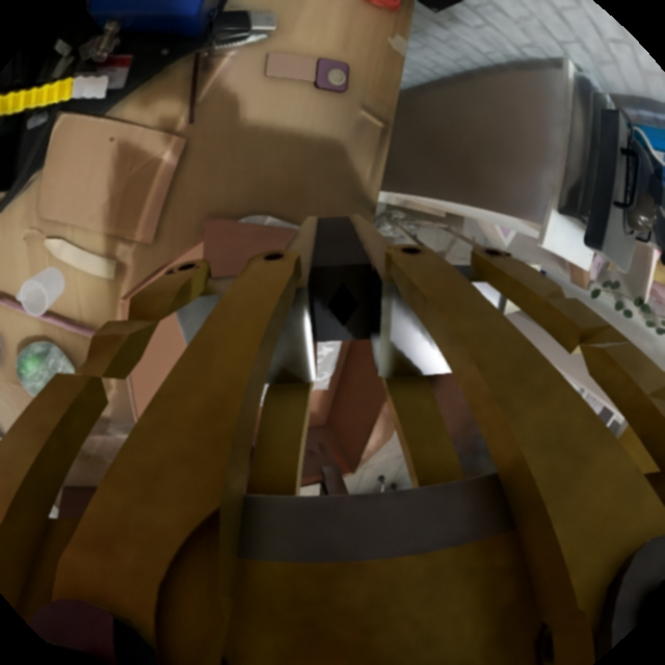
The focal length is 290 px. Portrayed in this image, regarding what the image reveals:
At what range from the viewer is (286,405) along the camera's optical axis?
57 millimetres

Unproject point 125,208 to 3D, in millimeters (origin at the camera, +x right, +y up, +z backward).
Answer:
(-185, 111, -197)

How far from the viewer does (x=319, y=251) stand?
7.3 cm

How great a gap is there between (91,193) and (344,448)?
1.363ft

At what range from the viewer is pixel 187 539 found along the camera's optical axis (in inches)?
0.57

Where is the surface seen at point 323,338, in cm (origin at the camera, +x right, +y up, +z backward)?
(-0.2, -0.1, -7.3)

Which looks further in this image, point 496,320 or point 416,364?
point 416,364

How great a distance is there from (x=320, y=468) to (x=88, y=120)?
462 millimetres

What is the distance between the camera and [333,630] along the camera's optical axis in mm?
10

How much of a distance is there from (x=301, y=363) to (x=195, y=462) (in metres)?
0.043

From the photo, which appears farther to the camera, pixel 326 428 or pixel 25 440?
pixel 326 428

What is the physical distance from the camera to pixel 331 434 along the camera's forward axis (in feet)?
1.345

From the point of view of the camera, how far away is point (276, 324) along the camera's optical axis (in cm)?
3.5

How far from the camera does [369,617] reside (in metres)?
0.011

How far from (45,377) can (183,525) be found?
36.0 cm

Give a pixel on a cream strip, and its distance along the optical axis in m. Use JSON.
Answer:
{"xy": [92, 260], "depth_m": 0.205}

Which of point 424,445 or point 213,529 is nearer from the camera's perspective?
point 213,529

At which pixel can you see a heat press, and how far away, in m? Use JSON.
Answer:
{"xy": [606, 178], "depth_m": 0.300}

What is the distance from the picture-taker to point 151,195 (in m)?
0.203
